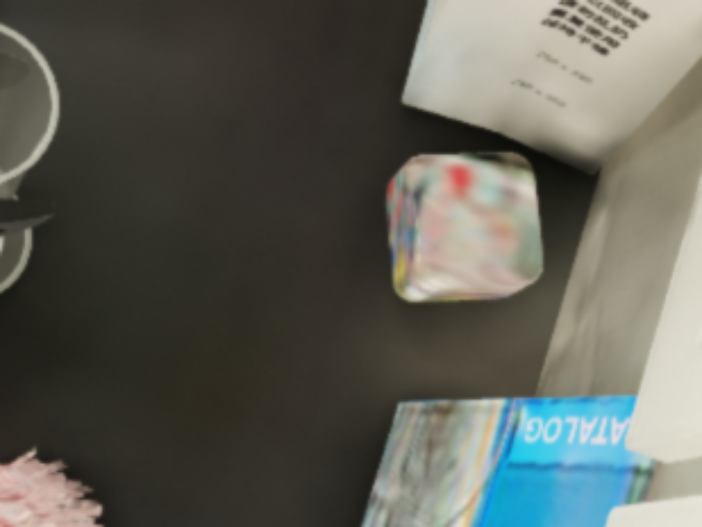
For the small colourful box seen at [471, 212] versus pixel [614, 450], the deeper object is the small colourful box seen at [471, 212].
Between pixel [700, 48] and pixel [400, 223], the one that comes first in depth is pixel [700, 48].
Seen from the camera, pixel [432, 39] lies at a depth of 53 centimetres.
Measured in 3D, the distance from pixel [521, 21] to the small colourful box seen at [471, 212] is 7 centimetres.
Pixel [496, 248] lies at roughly 55 centimetres from the camera.
